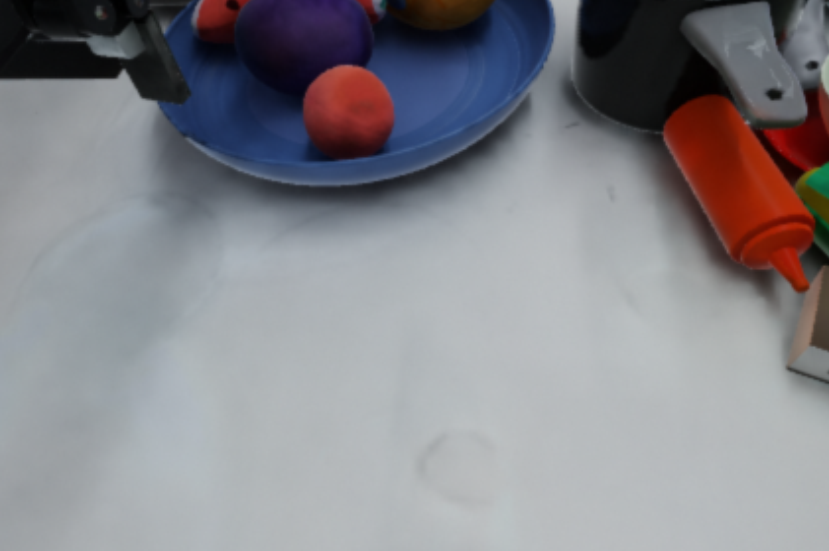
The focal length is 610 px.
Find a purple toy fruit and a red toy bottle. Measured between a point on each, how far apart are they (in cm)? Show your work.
Purple toy fruit: pixel (300, 50), depth ~ 34.6 cm
Red toy bottle: pixel (755, 241), depth ~ 26.2 cm
Offset in the image plane ~ 23.6 cm
Depth offset = 34.6 - 26.2 = 8.4 cm
Distance = sqrt(offset in the image plane**2 + depth offset**2) = sqrt(23.6**2 + 8.4**2) = 25.1 cm
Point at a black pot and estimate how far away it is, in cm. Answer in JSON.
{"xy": [640, 14], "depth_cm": 29.1}
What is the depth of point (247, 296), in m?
0.31
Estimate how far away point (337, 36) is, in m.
0.35
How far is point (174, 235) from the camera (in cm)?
34.4
